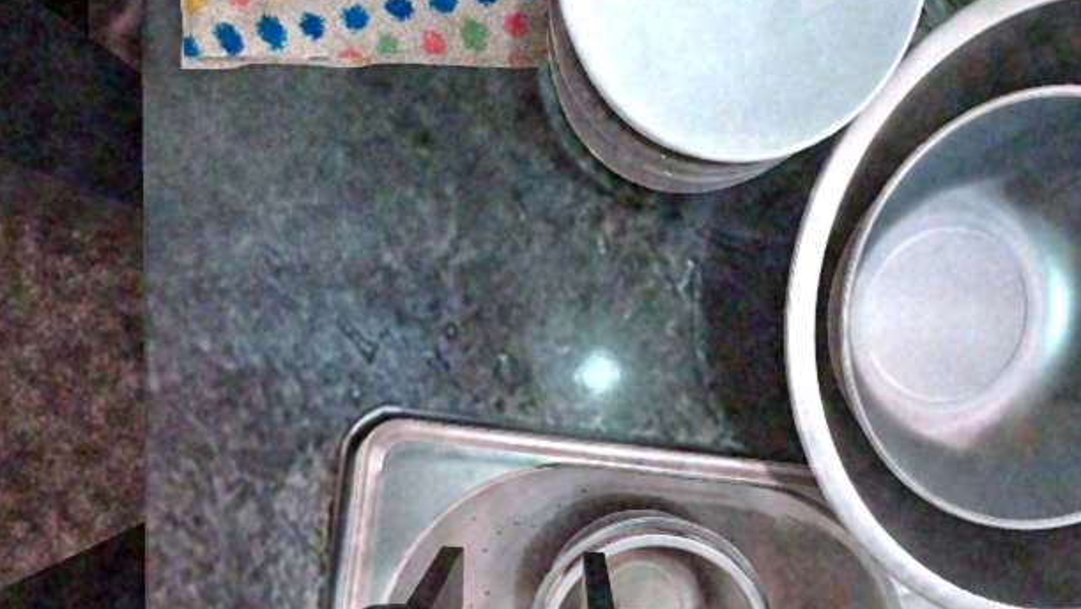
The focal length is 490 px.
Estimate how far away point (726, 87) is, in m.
0.233
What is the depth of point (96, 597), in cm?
43.0
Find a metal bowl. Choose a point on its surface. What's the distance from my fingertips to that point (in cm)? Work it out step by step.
Where the fingertips would meet: pixel (523, 580), depth ≈ 15.3 cm
Metal bowl: pixel (1046, 356), depth ≈ 28.5 cm
Ahead = object depth − fingertip depth = 28.5 − 15.3 = 13.2 cm
Right of the fingertips ≈ 29.7 cm
Down from the fingertips ≈ -7.0 cm
Total distance = √(ahead² + right² + down²) = √(13.2² + 29.7² + (-7.0)²) = 33.2 cm
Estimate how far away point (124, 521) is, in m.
1.004
